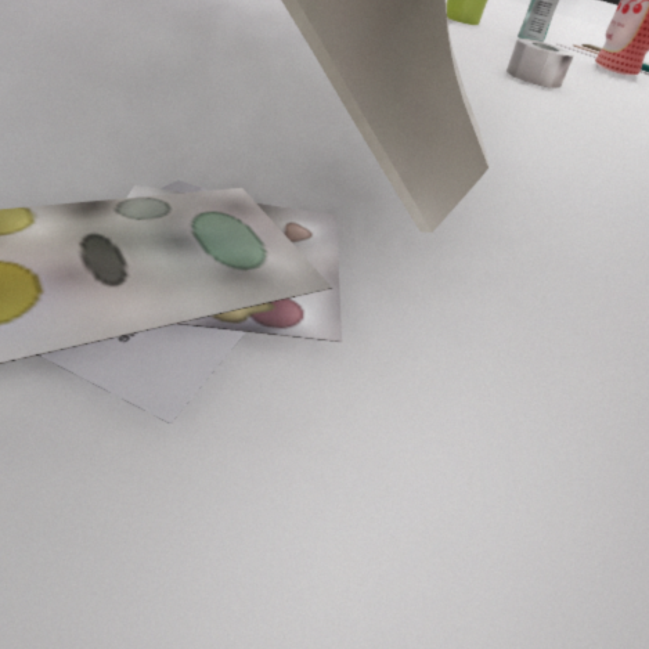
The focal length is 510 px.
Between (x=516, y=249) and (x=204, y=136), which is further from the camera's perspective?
(x=204, y=136)

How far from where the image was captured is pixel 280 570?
0.103 metres

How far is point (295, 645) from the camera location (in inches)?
3.68

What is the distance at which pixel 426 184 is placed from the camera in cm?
15.2

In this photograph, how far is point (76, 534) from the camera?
4.09 inches

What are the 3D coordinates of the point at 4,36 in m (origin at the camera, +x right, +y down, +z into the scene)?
(-0.196, -0.179, 0.330)

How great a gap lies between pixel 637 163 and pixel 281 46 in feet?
1.013

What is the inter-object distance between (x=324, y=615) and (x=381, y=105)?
12.2 cm

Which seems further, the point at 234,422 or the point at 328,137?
the point at 328,137

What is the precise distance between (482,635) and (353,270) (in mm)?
123

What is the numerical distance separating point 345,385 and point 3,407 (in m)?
0.081

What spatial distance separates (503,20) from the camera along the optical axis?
0.949 metres

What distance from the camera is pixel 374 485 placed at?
12.1 cm

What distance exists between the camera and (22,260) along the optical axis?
0.505ft

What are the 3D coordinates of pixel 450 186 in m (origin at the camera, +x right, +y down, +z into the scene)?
(0.040, -0.044, 0.158)

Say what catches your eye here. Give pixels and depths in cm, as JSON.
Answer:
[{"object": "cherry drink bottle", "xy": [640, 36], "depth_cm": 64.8}, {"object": "sticker sheet", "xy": [26, 271], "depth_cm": 15.0}]

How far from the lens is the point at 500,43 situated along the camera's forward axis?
70.3cm

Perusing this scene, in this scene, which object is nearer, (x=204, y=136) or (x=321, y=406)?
(x=321, y=406)
